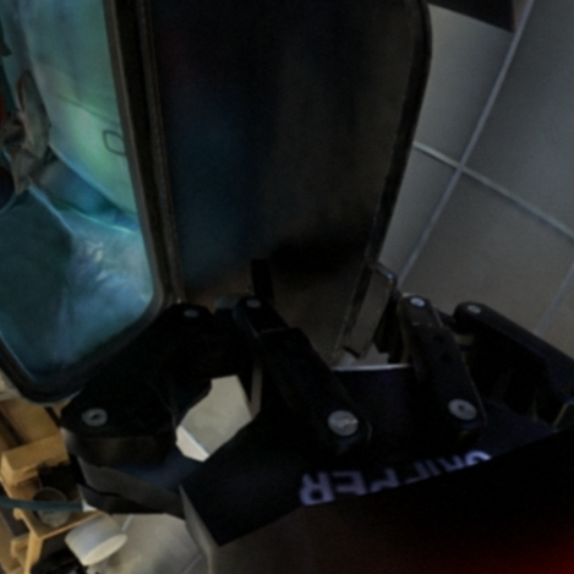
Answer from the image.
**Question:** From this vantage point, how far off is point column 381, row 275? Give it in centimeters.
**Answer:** 12.8 cm

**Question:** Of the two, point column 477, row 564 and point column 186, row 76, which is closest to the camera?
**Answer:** point column 477, row 564

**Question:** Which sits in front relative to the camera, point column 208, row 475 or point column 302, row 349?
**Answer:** point column 208, row 475

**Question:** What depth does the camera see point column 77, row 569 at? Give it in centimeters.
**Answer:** 45.0 cm

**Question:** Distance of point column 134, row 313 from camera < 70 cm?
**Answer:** yes

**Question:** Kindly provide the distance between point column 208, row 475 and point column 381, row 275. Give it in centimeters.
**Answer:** 8.0 cm

